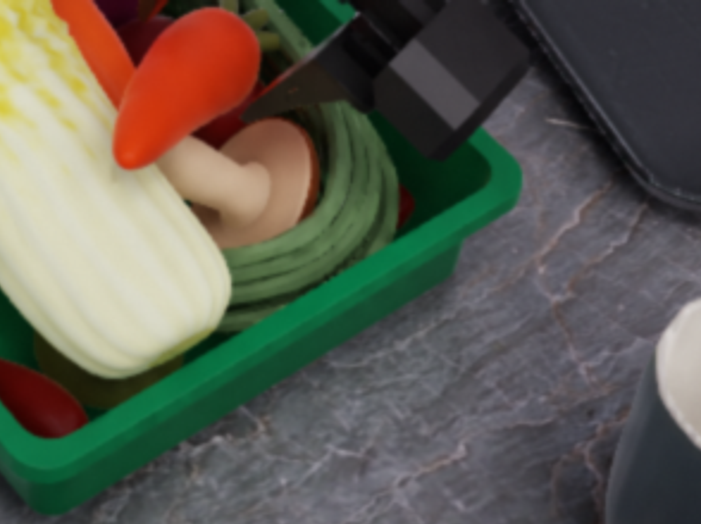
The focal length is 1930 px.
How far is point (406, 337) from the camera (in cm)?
80.3
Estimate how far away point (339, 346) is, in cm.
79.7
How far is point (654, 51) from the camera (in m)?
0.901
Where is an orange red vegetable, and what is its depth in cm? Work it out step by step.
Location: (184, 53)
Opposite edges: (157, 36), (213, 119)
Apparent span = sqrt((213 - 157)**2 + (119 - 36)**2) = 100 px
Physical span ~ 4.0 cm
Distance from the camera = focal length * physical span / apparent span = 1930 * 4.0 / 100 = 77.2 cm
